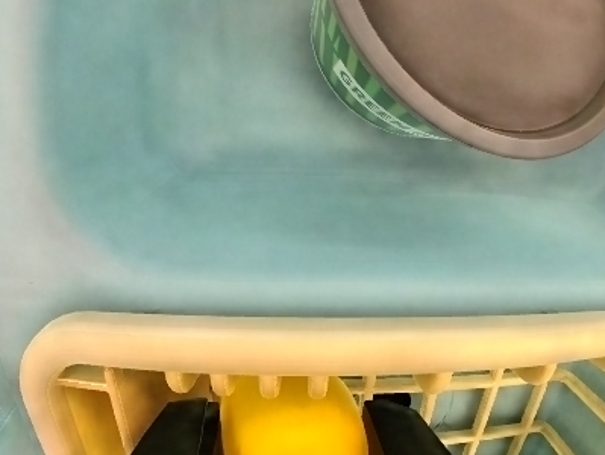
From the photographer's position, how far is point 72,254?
0.211ft

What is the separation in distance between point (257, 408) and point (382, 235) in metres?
0.044

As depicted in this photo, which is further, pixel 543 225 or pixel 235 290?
pixel 543 225

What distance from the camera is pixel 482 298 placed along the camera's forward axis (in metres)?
0.069

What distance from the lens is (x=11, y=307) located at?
0.215 feet

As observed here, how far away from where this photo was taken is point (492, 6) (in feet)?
0.191

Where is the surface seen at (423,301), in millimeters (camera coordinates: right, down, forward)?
(22, 13, 69)

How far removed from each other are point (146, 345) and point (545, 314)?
7.4cm

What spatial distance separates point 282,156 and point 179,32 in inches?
1.85

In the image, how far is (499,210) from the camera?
0.335 feet

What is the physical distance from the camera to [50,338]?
2.31 inches

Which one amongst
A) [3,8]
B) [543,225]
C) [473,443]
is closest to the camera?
[3,8]

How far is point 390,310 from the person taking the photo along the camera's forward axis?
69 mm

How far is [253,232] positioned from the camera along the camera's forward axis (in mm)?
84

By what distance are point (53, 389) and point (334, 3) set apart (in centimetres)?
8.5

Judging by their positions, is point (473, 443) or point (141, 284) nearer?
point (141, 284)

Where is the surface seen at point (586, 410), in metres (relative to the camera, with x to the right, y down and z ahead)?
(0.118, 0.070, 0.123)
